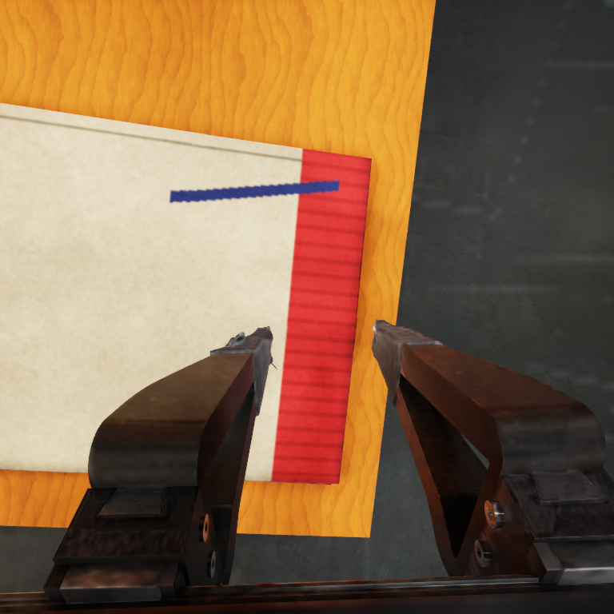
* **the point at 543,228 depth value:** 30.9 cm
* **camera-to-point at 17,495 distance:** 18.0 cm
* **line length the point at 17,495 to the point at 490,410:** 20.2 cm
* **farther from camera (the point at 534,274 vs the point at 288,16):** the point at 534,274
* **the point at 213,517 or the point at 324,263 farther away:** the point at 324,263
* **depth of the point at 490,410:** 7.7 cm
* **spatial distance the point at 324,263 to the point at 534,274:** 20.6 cm
